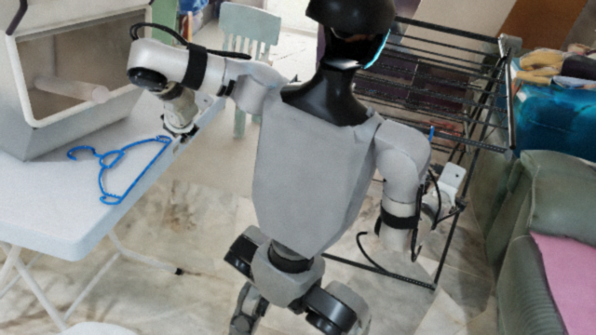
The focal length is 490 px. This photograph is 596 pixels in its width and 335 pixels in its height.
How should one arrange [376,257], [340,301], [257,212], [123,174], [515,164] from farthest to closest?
[376,257] > [515,164] > [123,174] > [340,301] > [257,212]

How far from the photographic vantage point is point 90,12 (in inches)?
39.20

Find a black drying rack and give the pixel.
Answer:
(506,48)

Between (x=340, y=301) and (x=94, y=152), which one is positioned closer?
(x=340, y=301)

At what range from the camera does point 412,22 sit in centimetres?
181.6

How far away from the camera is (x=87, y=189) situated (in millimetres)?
1028

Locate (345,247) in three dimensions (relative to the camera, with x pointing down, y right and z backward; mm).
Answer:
(347, 203, -2098)

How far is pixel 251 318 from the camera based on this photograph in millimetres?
1377

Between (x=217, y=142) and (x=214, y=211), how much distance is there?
1.935 ft

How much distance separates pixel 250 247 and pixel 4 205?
49.2 centimetres

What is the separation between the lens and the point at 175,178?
2334mm

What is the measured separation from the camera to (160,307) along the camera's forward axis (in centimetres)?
170.1

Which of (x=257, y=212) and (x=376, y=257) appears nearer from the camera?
(x=257, y=212)

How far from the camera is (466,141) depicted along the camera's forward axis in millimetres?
1240

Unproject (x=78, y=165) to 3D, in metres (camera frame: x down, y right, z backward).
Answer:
(-0.005, -0.493, -1.095)

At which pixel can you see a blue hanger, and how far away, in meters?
(99, 155), 1.118 meters

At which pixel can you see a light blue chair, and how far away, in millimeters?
[238,16], 2675 millimeters

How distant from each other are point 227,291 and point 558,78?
155.2 centimetres

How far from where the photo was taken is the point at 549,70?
6.946 feet

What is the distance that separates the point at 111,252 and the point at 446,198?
1360 mm
